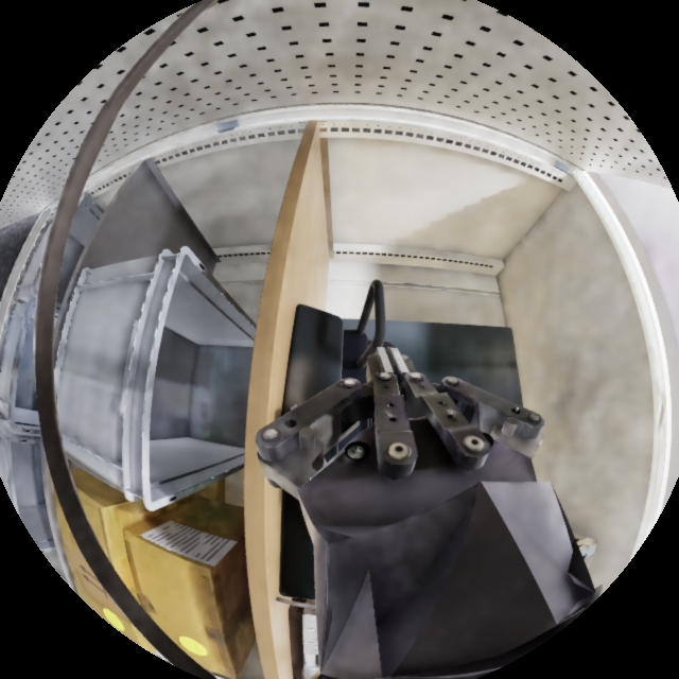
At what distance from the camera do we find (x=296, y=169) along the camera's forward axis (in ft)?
1.148

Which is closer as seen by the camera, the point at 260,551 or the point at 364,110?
the point at 260,551

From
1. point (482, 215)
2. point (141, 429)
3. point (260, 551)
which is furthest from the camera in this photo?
point (482, 215)

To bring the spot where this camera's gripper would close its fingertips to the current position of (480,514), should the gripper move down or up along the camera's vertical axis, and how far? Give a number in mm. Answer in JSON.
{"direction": "down", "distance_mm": 16}

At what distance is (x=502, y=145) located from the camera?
0.399 meters

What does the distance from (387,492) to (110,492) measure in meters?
0.546

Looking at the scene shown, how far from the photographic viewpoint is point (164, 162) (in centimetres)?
46.2

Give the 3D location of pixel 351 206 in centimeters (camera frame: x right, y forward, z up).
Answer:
(3.9, 73.1, 42.7)

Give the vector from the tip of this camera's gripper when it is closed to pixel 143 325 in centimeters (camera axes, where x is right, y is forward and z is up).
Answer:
(-31.7, 12.1, 3.5)

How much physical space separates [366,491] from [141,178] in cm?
83.5

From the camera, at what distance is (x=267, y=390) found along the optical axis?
24.7 centimetres

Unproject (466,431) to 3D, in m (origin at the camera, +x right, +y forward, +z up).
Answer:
(0.043, 0.074, -0.031)

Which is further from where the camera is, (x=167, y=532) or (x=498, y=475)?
(x=167, y=532)

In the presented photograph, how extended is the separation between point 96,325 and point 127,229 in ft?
1.070

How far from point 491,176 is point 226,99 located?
2.272 ft

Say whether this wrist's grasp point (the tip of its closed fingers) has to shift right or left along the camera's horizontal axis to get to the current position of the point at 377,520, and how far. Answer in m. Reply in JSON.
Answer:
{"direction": "left", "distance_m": 0.021}

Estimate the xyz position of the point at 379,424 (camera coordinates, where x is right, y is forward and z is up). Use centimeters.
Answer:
(1.4, 8.4, -3.0)

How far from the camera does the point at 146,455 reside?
23.7 cm

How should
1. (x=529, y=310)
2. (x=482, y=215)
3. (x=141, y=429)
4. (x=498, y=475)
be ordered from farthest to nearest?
1. (x=529, y=310)
2. (x=482, y=215)
3. (x=141, y=429)
4. (x=498, y=475)

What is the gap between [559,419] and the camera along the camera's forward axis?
21.35 inches

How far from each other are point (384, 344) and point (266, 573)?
0.415 meters

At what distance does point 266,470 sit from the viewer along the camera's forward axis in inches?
3.22

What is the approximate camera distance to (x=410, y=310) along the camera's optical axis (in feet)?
3.058

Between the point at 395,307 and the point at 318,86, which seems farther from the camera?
the point at 395,307

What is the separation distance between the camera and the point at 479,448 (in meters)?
0.065

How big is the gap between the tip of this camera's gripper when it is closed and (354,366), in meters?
0.231

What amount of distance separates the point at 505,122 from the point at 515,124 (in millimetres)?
20
